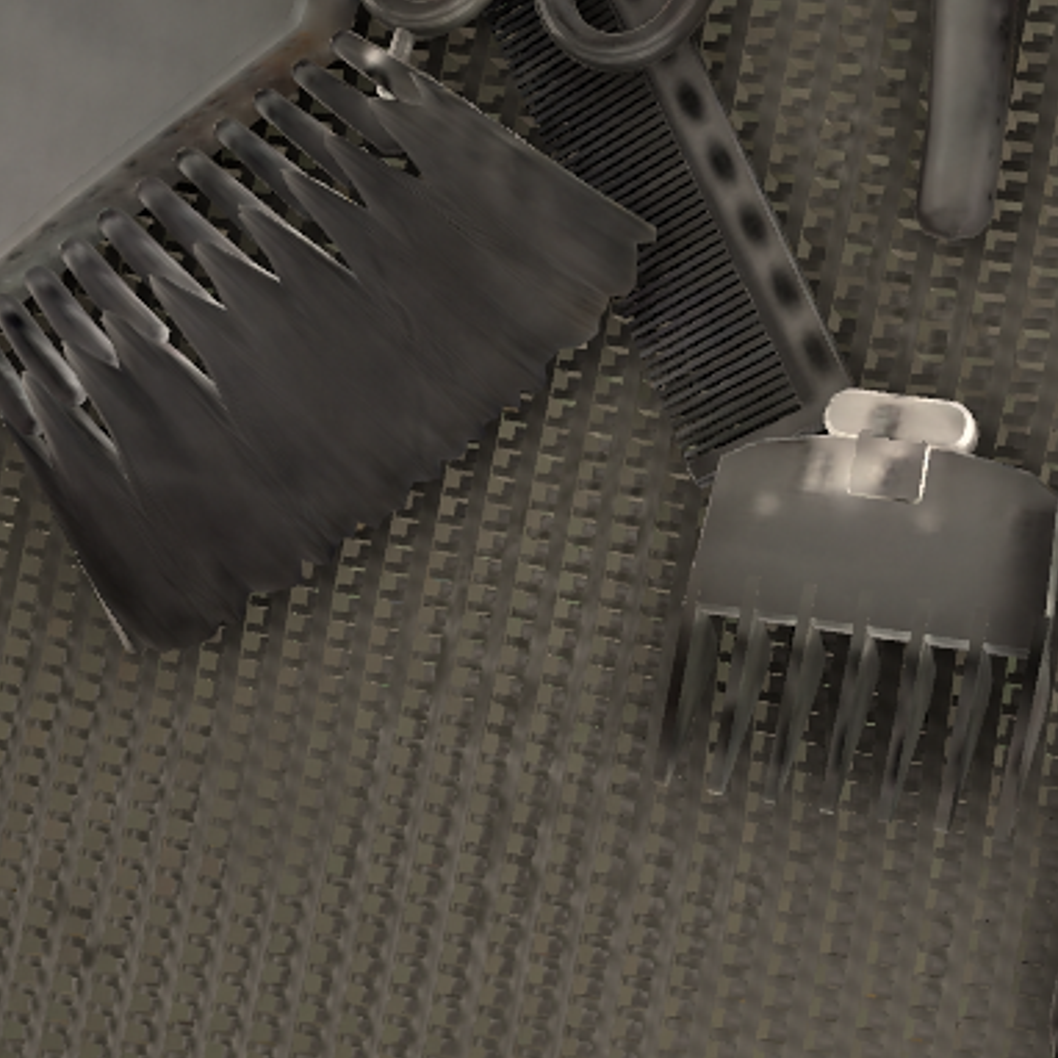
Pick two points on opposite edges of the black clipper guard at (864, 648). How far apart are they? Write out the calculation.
Actual span ≈ 5.3 cm
Opposite edges: (840, 794), (908, 396)
Apparent span = sqrt((908 - 840)^2 + (794 - 396)^2) = 404 px
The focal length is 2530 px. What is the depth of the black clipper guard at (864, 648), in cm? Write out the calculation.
Distance from the camera = focal length * actual span / apparent span = 2530 * 5.3 / 404 = 33.2 cm
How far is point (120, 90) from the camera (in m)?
0.364
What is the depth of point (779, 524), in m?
0.330
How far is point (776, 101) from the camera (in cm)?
35.1
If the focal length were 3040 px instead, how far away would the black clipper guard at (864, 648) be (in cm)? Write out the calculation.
Distance from the camera = focal length * actual span / apparent span = 3040 * 5.3 / 404 = 39.9 cm
